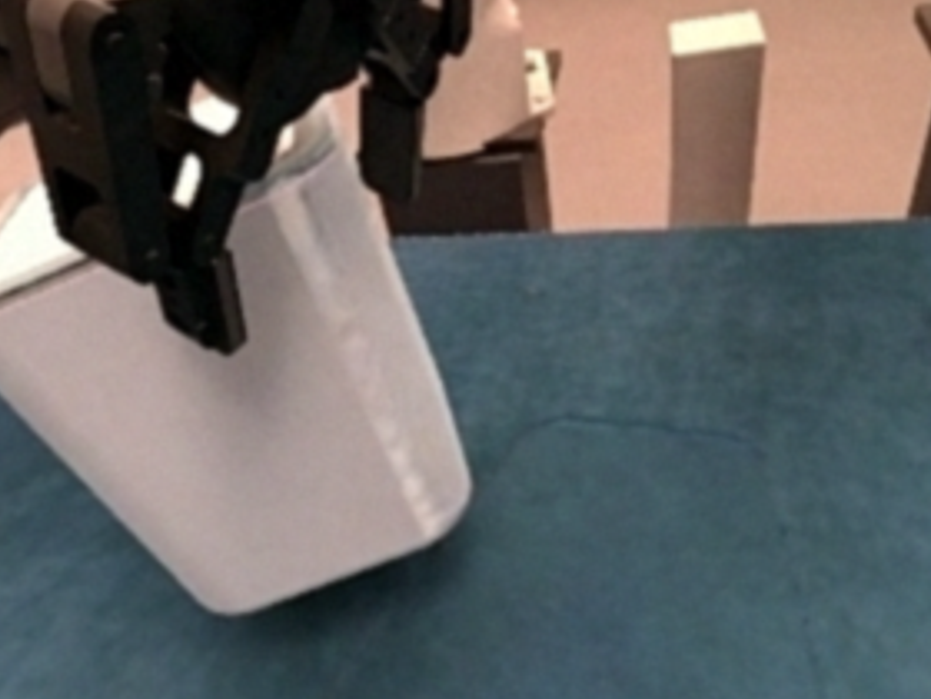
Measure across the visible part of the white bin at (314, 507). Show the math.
True size ≈ 13.2 cm
Edge pixels: (94, 492), (410, 303)
Apparent size = √((410 - 94)² + (492 - 303)²) = 368 px
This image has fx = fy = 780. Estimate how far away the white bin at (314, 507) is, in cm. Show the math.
Distance from the camera = focal length × true size / apparent size = 780 × 13.2 / 368 = 28.0 cm
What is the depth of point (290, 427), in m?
0.273
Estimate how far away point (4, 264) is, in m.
0.247
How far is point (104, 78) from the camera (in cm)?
14.7
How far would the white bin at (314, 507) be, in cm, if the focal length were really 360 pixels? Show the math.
Distance from the camera = focal length × true size / apparent size = 360 × 13.2 / 368 = 12.9 cm
